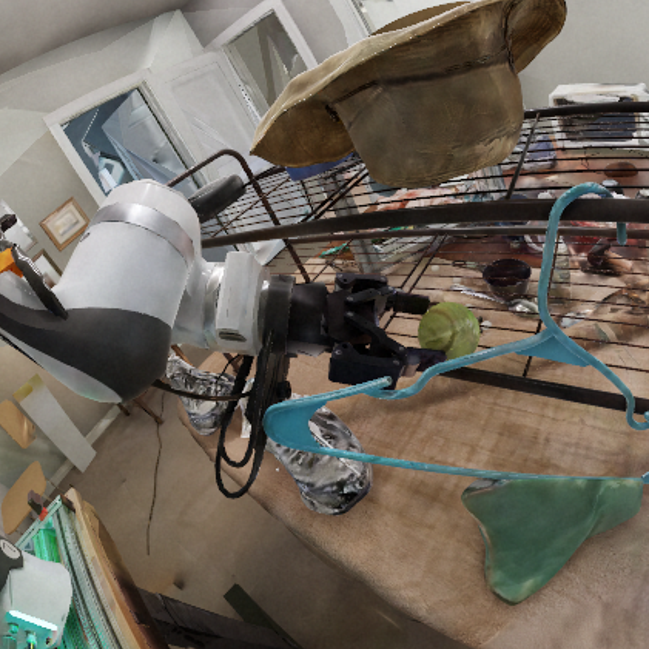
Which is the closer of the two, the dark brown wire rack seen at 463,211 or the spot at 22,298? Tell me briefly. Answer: It's the spot at 22,298.
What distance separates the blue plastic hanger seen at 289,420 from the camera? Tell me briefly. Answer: I'd say 28.1 cm.
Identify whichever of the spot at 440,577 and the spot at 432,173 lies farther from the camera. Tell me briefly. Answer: Looks like the spot at 440,577.
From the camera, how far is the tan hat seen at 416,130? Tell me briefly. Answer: Somewhere near 22.4 cm.
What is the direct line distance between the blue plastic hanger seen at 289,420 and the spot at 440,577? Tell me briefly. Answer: roughly 24.9 cm
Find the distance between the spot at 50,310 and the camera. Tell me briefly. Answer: The depth is 17.6 cm.
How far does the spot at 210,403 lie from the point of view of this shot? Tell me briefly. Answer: The spot at 210,403 sits about 62.2 cm away.
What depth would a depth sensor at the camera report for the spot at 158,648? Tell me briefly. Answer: Looks like 33.8 cm.
